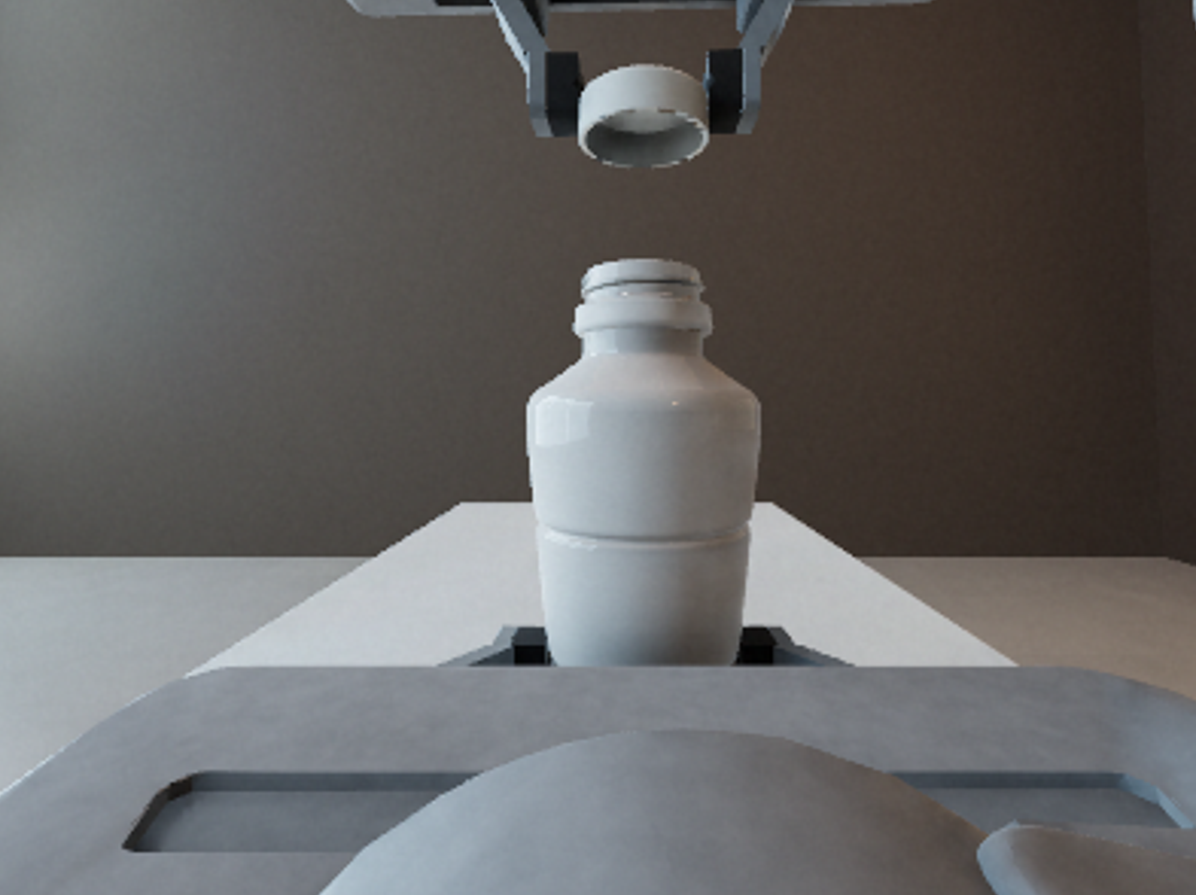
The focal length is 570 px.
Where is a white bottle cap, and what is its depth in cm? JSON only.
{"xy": [610, 132], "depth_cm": 18.4}
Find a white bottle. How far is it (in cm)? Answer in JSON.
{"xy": [646, 540], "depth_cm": 13.5}
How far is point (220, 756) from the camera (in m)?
0.09
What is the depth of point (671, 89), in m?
0.15
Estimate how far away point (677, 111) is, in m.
0.15
